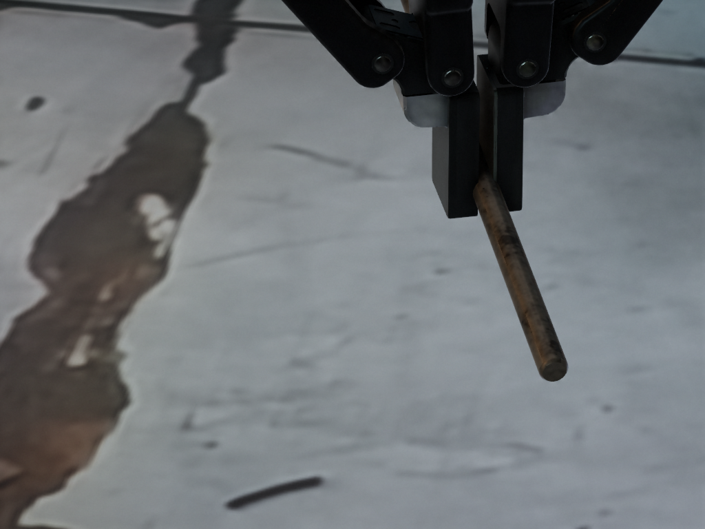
Let me know whether the long rusty rod seen at (516, 273) is farther from the camera than 290 mm. Yes or no?

Yes.

Let me know whether the surface at (393, 210) is farther from the camera than 1600 mm. Yes or no?

No.

Let me know whether the surface at (560, 83) is farther from the camera than 1800 mm. Yes or no?

No.

Let me know whether the surface at (690, 44) is farther from the camera than 450 mm. Yes or no?

Yes.

Let me know whether the surface at (306, 199) is farther from the camera than 2000 mm. Yes or no?

No.

Let me know whether the surface at (672, 158) is farther from the camera than 500 mm. Yes or no?

Yes.

